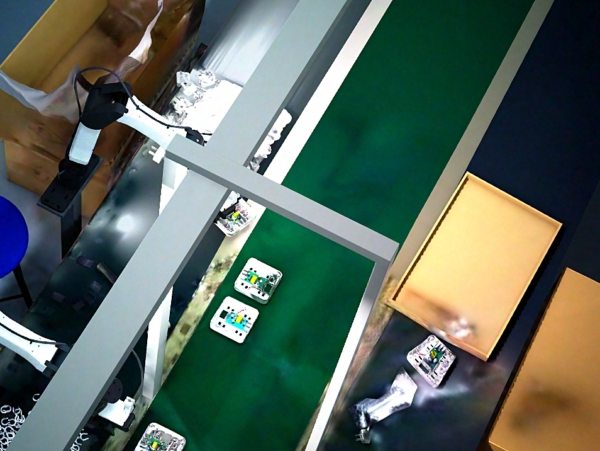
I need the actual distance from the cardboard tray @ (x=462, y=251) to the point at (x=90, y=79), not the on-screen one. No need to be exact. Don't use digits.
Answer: One hundred thirty-four centimetres.
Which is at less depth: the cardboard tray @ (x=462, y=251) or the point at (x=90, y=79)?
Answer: The cardboard tray @ (x=462, y=251).
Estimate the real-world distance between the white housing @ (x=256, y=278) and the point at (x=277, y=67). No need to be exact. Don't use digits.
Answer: One hundred nine centimetres.
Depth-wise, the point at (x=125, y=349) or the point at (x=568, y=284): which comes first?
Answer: The point at (x=125, y=349).
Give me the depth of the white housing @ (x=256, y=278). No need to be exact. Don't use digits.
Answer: Three hundred sixty-nine centimetres.
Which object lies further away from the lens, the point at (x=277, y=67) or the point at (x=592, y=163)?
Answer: The point at (x=592, y=163).
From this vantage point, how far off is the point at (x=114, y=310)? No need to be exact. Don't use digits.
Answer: Two hundred thirty-nine centimetres.
